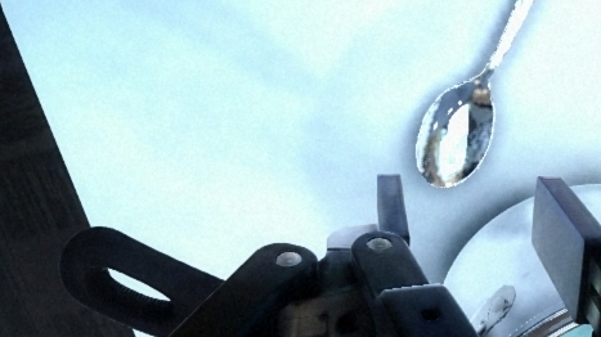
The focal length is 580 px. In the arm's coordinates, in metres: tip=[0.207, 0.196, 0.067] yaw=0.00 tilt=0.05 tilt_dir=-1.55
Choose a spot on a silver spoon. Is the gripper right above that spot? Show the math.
Silver spoon: at (463, 144)
Going straight down, the gripper lands at: (421, 79)
Error right in the picture ≈ 0.021 m
Error up in the picture ≈ -0.032 m
Picture right, in the arm's axes = (cos(yaw), sin(yaw)) = (cos(0.00), sin(0.00)) = (1.000, 0.000)
Picture up, in the arm's axes = (-sin(yaw), cos(yaw)) = (0.000, 1.000)
Move = error right × picture right + error up × picture up = 0.021 × (1.000, 0.000) + (-0.032) × (0.000, 1.000) = (0.021, -0.032) m
Goal = tip + move = (0.207, 0.196) + (0.021, -0.032) = (0.228, 0.164) m
Distance to move = √(0.021² + (-0.032)²) = 0.038 m
Lined up (within 0.02 m)? 0.038 ≥ 0.02, so no
